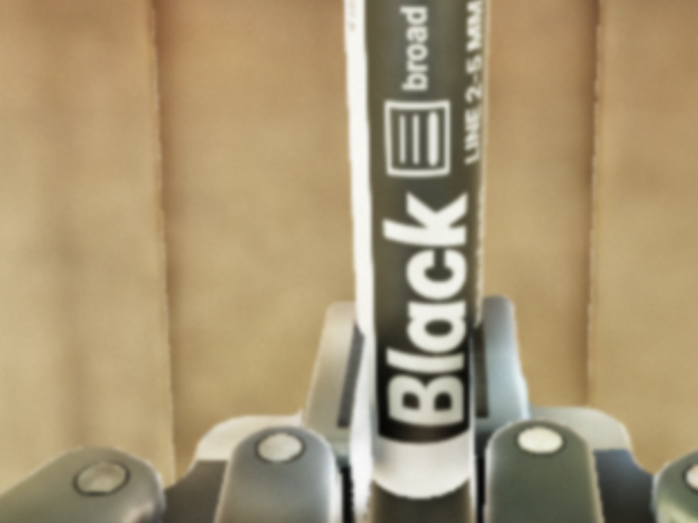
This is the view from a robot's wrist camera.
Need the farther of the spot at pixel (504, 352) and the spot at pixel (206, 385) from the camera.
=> spot at pixel (206, 385)
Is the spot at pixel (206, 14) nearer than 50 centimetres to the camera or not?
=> Yes
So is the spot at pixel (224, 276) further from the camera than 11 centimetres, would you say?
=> Yes
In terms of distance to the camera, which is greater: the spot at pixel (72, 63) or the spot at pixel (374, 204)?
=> spot at pixel (72, 63)
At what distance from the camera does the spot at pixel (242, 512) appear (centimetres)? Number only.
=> 11.7
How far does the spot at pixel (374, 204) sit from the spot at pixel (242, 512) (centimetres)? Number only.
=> 4.5
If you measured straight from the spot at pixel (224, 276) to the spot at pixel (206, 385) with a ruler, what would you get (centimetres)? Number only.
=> 2.4
